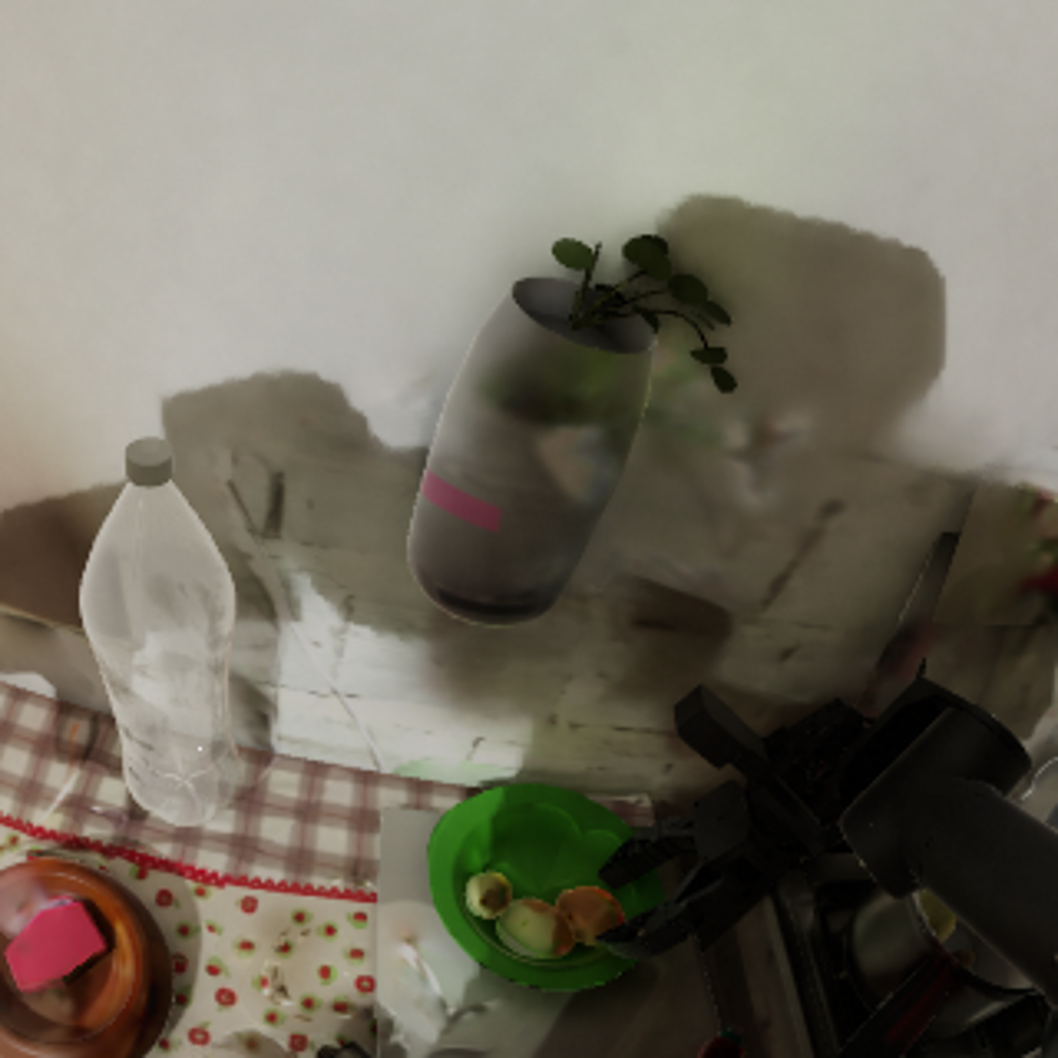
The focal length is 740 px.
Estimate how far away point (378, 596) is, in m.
0.527
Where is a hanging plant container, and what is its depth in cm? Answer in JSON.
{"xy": [570, 362], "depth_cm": 33.2}
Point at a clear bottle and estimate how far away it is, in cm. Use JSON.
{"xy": [160, 586], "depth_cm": 37.5}
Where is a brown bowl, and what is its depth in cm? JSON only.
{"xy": [133, 990], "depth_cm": 33.9}
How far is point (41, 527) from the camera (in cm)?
43.9
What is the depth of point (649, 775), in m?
0.714
